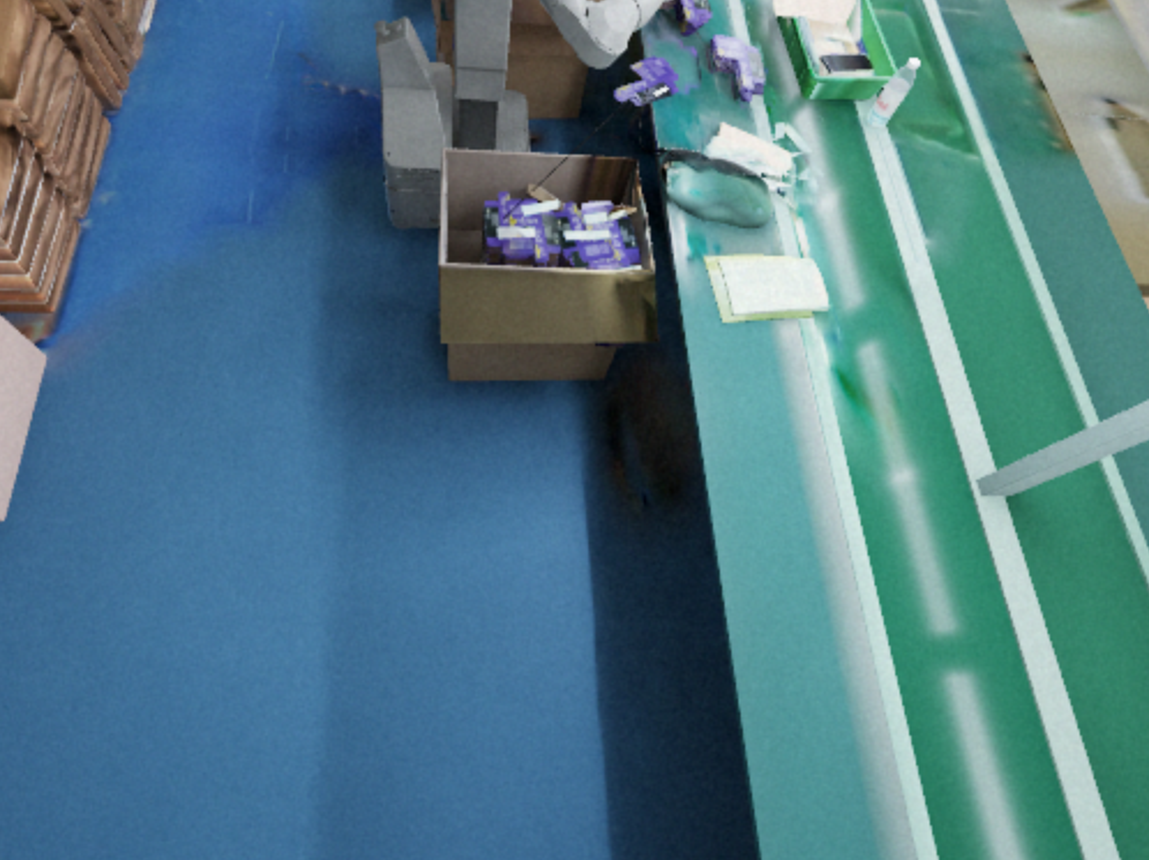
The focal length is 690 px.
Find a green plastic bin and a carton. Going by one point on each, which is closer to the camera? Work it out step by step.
Green plastic bin: pixel (857, 31), depth ≈ 212.1 cm
Carton: pixel (527, 298), depth ≈ 173.8 cm
Comparison: 173.8 < 212.1
Answer: carton
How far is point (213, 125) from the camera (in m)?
2.601
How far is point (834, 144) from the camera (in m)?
1.976
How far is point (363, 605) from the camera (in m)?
1.988
